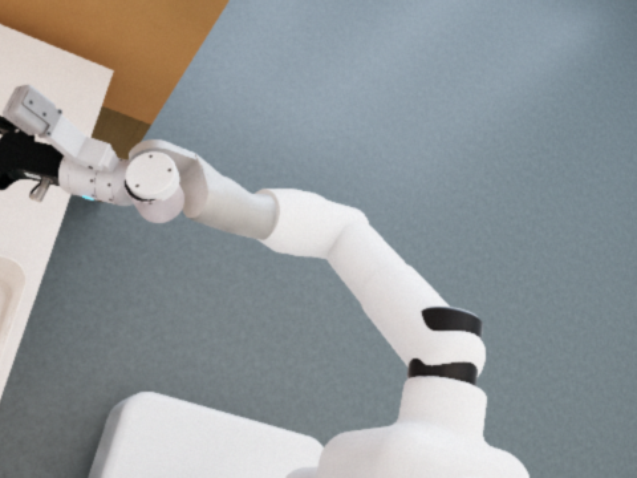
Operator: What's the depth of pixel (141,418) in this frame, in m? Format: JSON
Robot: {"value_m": 1.62}
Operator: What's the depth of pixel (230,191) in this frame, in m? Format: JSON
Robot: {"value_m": 0.93}
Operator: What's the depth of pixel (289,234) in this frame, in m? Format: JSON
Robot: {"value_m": 0.99}
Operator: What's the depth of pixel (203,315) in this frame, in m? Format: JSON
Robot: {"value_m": 2.01}
